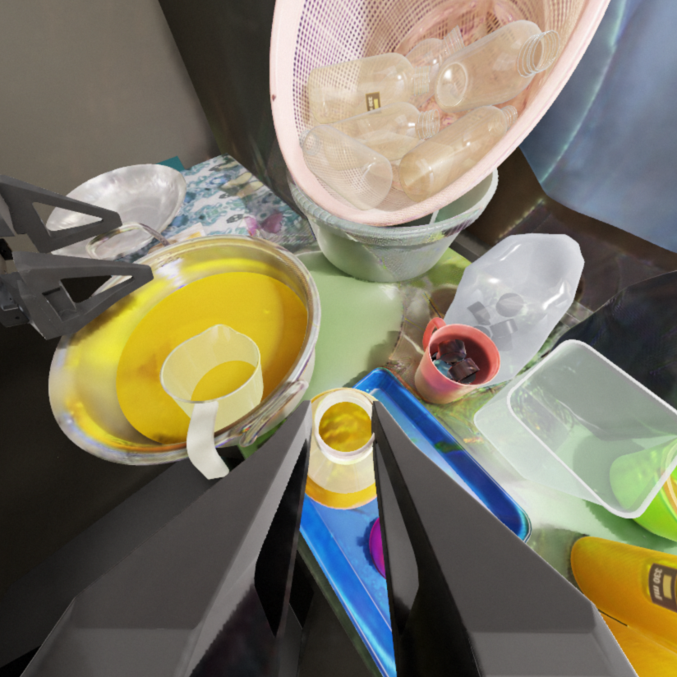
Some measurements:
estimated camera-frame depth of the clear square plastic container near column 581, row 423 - 30.8 centimeters
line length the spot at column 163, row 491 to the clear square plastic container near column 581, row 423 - 100.2 centimeters
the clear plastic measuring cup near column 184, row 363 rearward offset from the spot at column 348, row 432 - 14.8 centimeters
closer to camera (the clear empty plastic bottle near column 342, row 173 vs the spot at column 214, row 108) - the clear empty plastic bottle near column 342, row 173
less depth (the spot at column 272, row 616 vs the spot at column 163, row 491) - the spot at column 272, row 616
